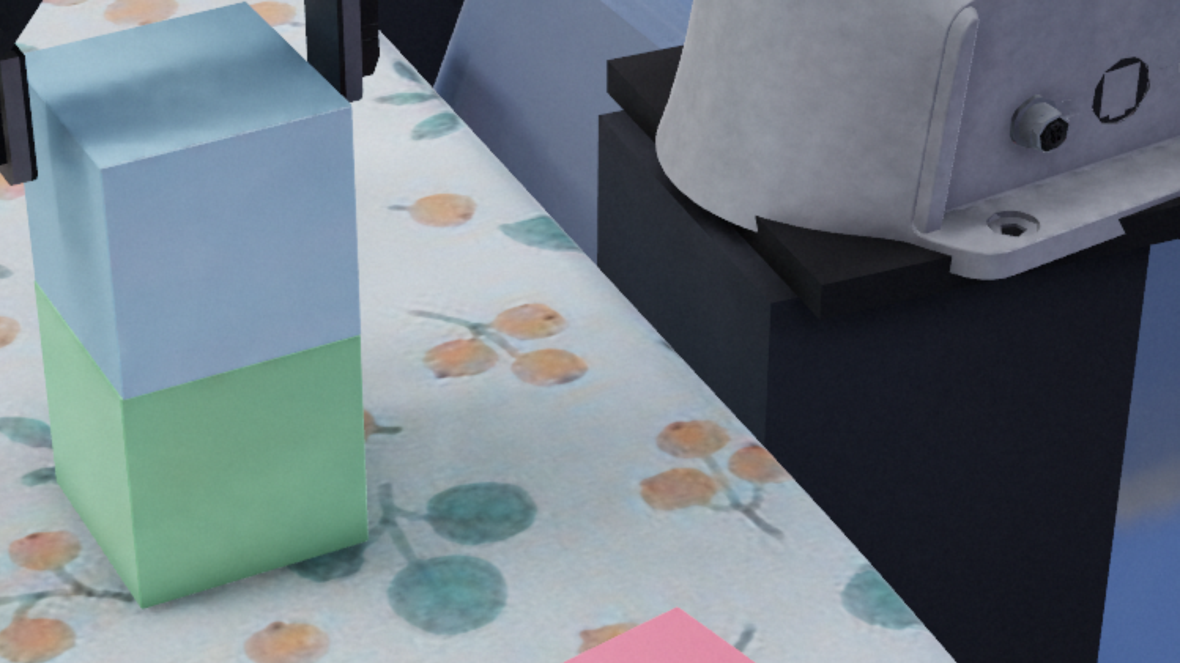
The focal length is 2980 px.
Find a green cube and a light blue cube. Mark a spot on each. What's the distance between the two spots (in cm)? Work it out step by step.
Green cube: at (263, 437), depth ≈ 81.3 cm
Light blue cube: at (131, 219), depth ≈ 75.8 cm
Offset in the image plane ≈ 6.3 cm
Depth offset = 81.3 - 75.8 = 5.5 cm
Distance = sqrt(offset in the image plane^2 + depth offset^2) = sqrt(6.3^2 + 5.5^2) = 8.4 cm
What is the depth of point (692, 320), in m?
1.02
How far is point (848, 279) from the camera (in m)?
0.94
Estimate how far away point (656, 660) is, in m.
0.69
